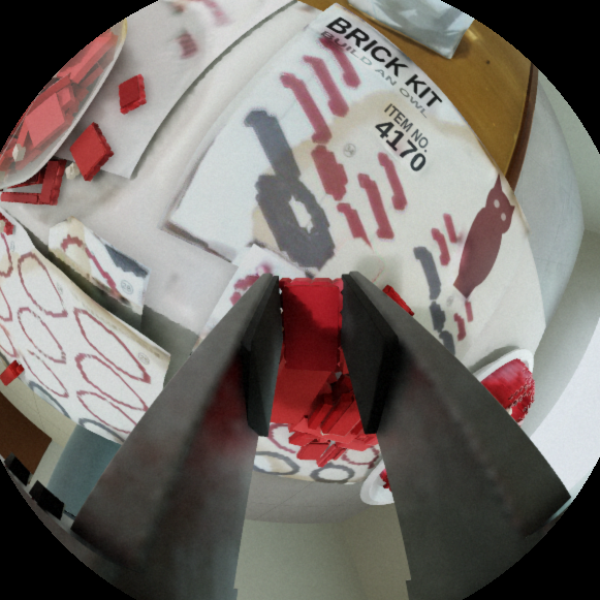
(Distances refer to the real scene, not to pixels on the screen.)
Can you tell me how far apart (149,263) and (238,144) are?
0.283ft

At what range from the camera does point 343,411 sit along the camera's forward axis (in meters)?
0.154

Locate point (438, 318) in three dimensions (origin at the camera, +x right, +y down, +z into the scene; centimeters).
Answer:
(11.7, 1.5, 17.1)

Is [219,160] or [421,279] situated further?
[421,279]

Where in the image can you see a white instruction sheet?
(333, 116)

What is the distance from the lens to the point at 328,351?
0.092m

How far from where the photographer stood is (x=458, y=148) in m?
0.123

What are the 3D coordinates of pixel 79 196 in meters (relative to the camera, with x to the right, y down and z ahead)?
(-0.144, -0.069, 0.091)

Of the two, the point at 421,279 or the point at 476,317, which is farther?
the point at 476,317

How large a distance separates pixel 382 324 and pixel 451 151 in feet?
0.563

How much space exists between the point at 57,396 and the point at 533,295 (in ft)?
1.949

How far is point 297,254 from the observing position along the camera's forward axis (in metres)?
0.133

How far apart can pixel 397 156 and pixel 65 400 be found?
35.9 centimetres

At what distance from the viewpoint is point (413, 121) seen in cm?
11.2

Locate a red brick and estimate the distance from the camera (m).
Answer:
(308,338), 0.091 m

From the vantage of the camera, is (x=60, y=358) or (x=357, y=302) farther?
(x=60, y=358)

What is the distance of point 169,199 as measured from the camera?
0.106 m

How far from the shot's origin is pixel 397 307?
51mm

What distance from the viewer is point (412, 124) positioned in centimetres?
11.3
